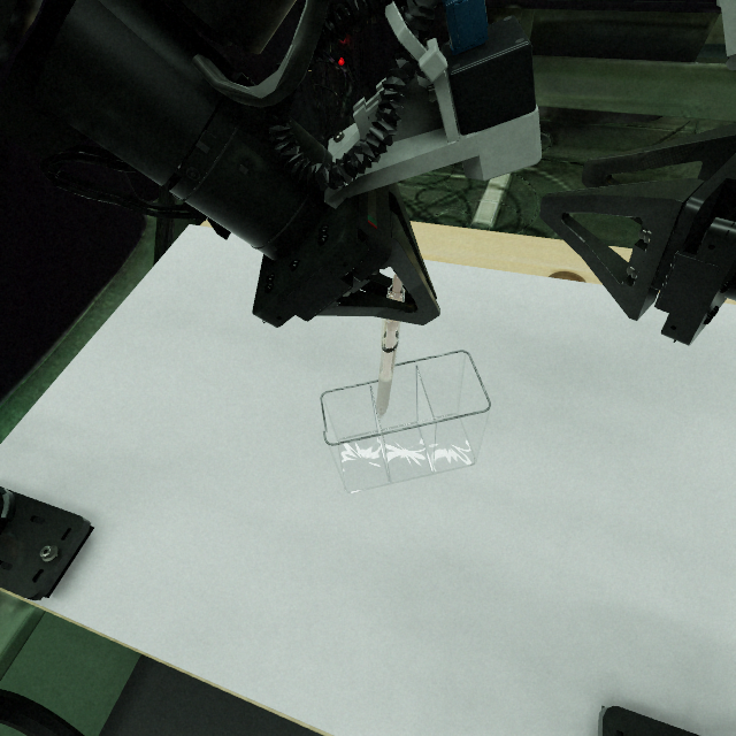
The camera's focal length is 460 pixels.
how much behind the clear plastic pen holder at (441, 431) is the spot at (695, 71)
=> 1.03 m.
how much behind the spot at (304, 220) is the spot at (32, 512)
=> 0.21 m.
For this image, determine the depth of the spot at (18, 320).
=> 1.36 m.
